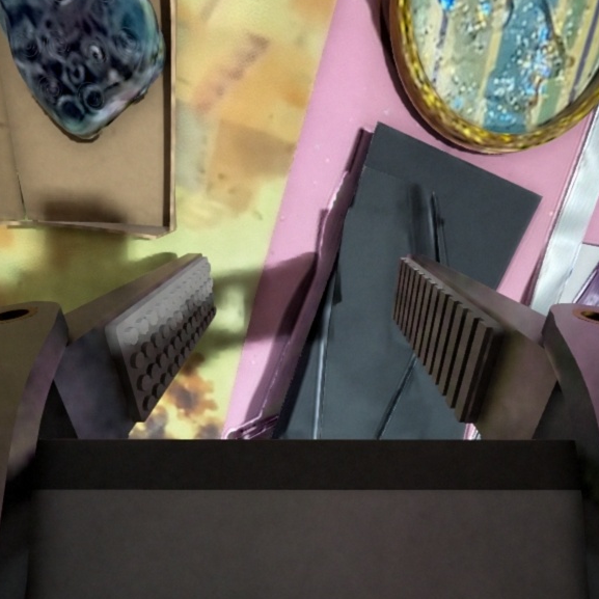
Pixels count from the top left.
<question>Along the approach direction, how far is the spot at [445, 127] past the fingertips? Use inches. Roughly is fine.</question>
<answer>2 in</answer>
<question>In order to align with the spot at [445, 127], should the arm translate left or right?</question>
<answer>Right</answer>
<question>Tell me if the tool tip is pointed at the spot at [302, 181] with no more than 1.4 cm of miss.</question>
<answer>No</answer>
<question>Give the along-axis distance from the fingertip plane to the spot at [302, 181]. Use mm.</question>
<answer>59 mm</answer>
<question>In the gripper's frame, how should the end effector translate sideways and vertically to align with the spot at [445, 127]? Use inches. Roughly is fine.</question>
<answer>3 in to the right; 2 in up</answer>
